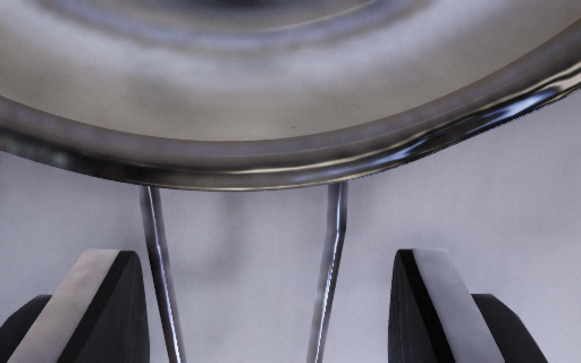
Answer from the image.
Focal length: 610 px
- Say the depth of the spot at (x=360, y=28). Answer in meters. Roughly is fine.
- 0.07 m
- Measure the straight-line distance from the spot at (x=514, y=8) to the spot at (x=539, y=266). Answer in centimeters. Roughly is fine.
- 6 cm
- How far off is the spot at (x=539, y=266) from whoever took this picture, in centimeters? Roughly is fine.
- 10 cm
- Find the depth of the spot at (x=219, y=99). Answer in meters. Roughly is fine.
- 0.07 m
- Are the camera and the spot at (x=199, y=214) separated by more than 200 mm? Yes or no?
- no
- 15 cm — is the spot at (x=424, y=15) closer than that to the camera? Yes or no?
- yes
